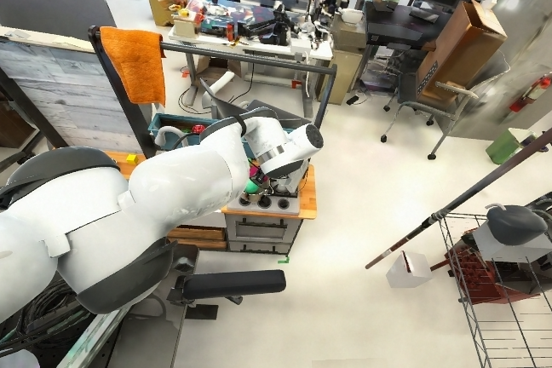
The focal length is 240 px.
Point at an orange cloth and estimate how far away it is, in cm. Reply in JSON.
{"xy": [140, 88], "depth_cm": 75.7}
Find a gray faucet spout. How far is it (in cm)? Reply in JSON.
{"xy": [160, 135], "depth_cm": 89.7}
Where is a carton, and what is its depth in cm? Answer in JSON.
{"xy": [479, 32], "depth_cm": 143.7}
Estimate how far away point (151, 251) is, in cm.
29.6
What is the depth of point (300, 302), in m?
1.34
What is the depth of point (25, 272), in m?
0.22
